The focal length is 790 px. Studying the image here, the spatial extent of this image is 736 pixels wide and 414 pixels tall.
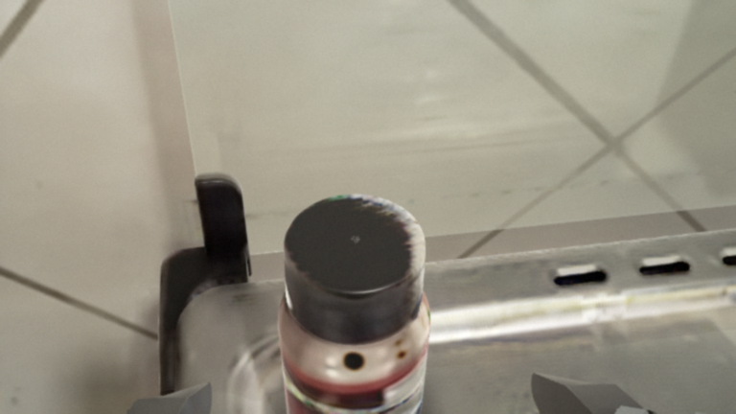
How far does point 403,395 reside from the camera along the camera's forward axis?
0.261 meters

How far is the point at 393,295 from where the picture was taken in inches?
8.97

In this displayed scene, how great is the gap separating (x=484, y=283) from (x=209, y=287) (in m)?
0.125

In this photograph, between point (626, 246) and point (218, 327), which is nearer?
point (218, 327)

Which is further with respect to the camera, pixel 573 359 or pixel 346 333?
pixel 573 359

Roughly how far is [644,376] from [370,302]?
6.28 inches

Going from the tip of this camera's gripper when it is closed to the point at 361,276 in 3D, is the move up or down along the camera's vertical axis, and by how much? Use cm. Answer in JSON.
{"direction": "up", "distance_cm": 2.9}

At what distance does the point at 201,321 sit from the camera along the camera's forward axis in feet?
1.098

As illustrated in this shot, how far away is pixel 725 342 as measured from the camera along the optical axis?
34.2 cm

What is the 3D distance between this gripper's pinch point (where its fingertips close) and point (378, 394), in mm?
23

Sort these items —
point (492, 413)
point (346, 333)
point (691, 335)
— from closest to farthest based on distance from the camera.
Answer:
point (346, 333)
point (492, 413)
point (691, 335)

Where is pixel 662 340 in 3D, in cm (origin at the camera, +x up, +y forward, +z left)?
(-5.8, 34.2, -12.8)

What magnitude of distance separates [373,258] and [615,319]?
0.535 feet

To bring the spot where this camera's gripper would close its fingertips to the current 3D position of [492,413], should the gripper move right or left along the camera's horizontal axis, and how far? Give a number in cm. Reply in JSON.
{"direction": "right", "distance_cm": 4.9}

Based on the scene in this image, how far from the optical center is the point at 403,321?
24.0 cm

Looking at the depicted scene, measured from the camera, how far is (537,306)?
1.135 ft

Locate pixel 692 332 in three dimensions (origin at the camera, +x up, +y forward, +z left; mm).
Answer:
(-55, 346, -142)

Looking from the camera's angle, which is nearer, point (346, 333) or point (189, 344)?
point (346, 333)

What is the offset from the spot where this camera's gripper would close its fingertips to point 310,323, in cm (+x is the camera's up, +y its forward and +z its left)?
(1.4, 0.6, 1.8)

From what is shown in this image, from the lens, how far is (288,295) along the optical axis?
9.55 inches

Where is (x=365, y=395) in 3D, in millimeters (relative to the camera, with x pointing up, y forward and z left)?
(-60, 250, 1)

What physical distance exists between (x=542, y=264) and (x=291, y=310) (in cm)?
15.6

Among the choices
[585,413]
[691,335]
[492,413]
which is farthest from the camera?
[691,335]

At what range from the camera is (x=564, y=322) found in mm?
347

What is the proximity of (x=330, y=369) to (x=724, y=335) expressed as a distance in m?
0.196

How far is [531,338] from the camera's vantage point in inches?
13.45
